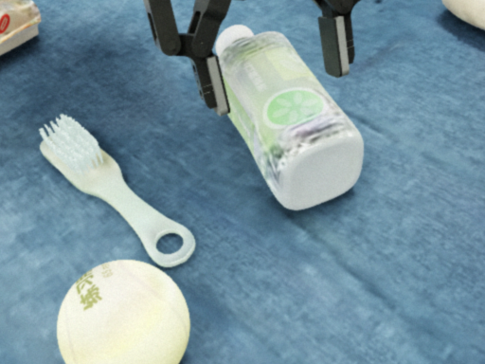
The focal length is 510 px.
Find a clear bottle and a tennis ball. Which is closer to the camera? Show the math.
Clear bottle: pixel (298, 133), depth ~ 29.1 cm
Tennis ball: pixel (102, 327), depth ~ 22.2 cm
Compare the depths: 22.2 < 29.1
Closer: tennis ball
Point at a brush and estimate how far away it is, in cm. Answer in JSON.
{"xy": [70, 160], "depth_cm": 35.0}
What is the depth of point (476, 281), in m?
0.28
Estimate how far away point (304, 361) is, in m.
0.26
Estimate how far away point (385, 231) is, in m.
0.31
